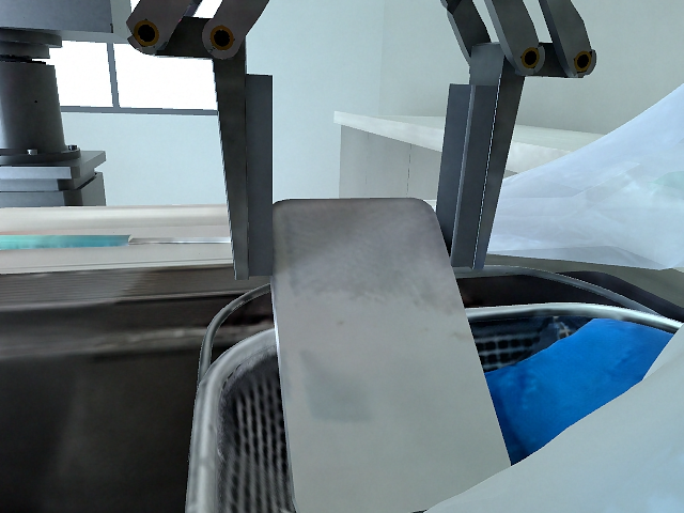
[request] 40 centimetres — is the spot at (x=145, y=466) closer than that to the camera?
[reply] yes
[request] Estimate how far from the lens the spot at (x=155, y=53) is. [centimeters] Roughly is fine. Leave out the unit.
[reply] 13
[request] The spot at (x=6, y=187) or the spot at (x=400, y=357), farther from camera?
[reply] spot at (x=6, y=187)
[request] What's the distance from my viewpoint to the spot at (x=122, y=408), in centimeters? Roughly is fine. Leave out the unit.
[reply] 24
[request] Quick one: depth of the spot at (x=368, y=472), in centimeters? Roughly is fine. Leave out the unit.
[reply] 14
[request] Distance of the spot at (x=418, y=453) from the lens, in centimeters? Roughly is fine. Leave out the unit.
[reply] 14
